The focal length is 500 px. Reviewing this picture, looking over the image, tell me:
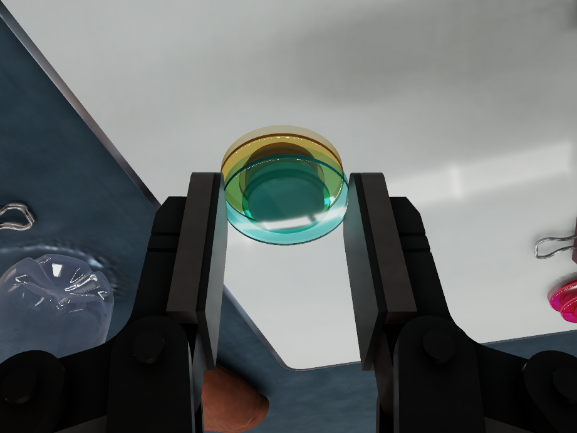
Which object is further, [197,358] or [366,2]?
[366,2]

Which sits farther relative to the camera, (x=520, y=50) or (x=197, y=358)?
(x=520, y=50)

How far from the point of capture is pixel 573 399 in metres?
0.075

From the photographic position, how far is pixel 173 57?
150 mm

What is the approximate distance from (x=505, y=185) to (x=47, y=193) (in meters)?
0.184

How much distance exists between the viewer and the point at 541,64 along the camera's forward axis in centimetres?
15.5

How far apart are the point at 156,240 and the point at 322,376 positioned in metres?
0.276

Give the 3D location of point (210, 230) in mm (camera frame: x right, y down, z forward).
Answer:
(-15, 3, 98)

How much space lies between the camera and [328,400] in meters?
0.384

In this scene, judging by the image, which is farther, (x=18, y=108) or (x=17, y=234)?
(x=17, y=234)

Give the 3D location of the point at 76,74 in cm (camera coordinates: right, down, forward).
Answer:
(-6.7, -4.5, 15.4)

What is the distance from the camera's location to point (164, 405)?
0.074 metres

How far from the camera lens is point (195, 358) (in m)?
0.086

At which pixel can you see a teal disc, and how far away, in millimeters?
(285, 200), 116 millimeters

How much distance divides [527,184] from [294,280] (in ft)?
0.367

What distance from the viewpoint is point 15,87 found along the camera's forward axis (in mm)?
163

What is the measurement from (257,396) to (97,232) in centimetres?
18.0

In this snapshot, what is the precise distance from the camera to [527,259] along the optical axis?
237 millimetres
